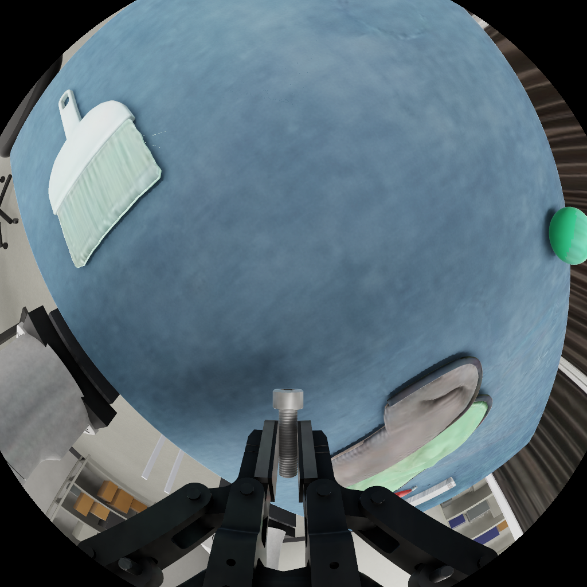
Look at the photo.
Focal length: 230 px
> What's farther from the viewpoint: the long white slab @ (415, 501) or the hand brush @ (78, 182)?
The long white slab.
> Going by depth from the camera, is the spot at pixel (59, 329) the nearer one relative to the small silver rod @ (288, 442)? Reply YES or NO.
NO.
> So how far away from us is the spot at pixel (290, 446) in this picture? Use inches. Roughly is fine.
Roughly 4 inches.
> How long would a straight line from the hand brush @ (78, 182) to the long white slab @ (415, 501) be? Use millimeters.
Roughly 711 millimeters.
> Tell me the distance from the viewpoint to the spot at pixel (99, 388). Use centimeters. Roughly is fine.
Roughly 20 centimeters.
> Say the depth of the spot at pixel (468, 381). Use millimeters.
Roughly 169 millimeters.
